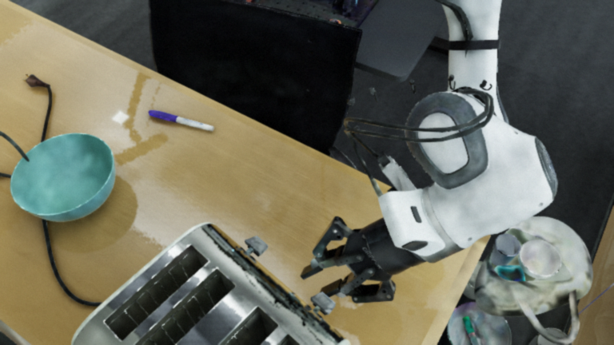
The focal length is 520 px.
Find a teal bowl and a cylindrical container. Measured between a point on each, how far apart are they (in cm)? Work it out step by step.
Teal bowl: pixel (72, 184), depth ≈ 93.4 cm
Cylindrical container: pixel (505, 249), depth ≈ 155.1 cm
Offset across the image ≈ 104.0 cm
Depth offset = 155.1 − 93.4 = 61.7 cm
Distance = √(offset across the image² + depth offset²) = √(104.0² + 61.7²) = 120.9 cm
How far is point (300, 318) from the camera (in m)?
0.611
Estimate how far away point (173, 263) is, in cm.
66.3
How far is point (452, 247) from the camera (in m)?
0.609
